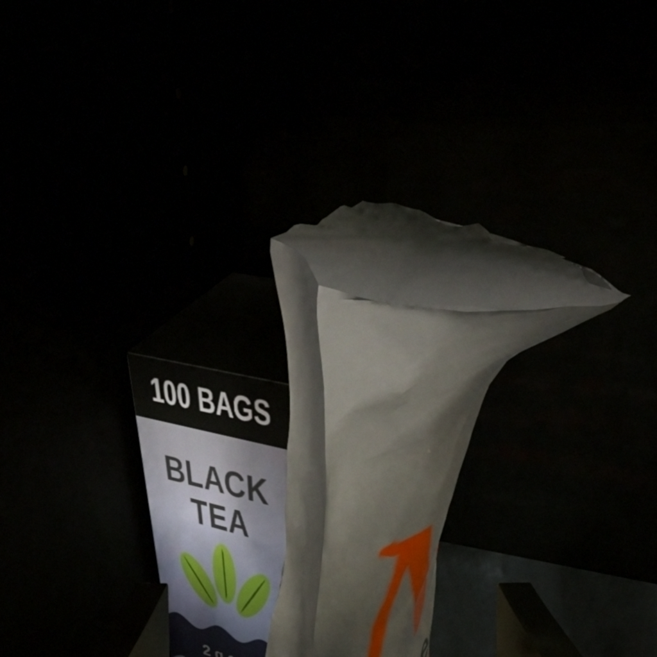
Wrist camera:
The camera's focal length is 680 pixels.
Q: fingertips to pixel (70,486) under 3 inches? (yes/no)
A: No
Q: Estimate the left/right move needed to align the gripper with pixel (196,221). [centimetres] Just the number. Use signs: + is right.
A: -6.2
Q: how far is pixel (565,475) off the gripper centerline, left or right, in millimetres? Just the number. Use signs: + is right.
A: 125
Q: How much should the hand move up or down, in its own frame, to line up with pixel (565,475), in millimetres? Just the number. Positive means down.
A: 28
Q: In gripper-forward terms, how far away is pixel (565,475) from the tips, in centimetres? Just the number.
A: 19.8
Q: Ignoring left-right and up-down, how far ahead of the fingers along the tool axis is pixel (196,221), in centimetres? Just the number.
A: 15.9
